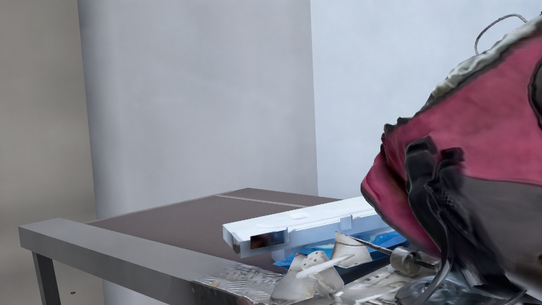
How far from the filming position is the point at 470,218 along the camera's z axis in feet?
1.975

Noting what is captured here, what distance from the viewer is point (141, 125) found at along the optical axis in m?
2.252

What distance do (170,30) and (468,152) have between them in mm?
1528

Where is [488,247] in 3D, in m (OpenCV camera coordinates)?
(0.203, 0.089, 0.603)

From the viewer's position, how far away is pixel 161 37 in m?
2.068

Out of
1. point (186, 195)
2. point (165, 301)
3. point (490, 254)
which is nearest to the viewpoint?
point (490, 254)

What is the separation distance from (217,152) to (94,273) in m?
0.852

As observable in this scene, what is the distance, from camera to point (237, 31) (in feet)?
5.744

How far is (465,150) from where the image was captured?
0.635m

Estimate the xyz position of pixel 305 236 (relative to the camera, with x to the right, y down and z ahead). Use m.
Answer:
(0.048, 0.118, 0.902)

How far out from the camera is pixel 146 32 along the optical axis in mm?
2142

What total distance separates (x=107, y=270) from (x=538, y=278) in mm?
686

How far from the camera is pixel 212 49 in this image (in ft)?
6.081

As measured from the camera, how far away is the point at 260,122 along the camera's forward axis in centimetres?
172.1

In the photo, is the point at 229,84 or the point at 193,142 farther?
the point at 193,142

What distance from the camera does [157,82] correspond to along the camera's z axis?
2125 millimetres

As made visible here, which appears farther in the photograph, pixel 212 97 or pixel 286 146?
pixel 212 97

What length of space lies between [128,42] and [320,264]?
170.8cm

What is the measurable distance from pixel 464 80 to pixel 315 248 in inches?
14.15

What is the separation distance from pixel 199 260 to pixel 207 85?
101.7 centimetres

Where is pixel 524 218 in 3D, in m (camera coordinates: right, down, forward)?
(0.234, 0.061, 0.597)

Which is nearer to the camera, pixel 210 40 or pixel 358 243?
pixel 358 243

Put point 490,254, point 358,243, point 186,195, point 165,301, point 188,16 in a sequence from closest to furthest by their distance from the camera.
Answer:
point 490,254
point 358,243
point 165,301
point 188,16
point 186,195
